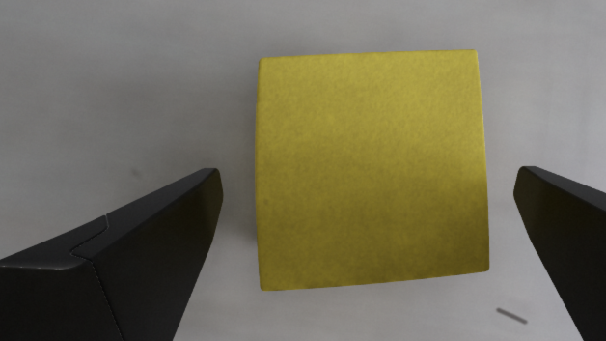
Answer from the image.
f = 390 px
How far do I shift left or right to line up with the spot at (x=117, y=138)? Tell me briefly. -> 96 mm to the left to line up with the spot at (x=117, y=138).
So how far away from us is the spot at (x=117, y=138) in this picture? Tell me briefly. -> I'd estimate 151 mm.
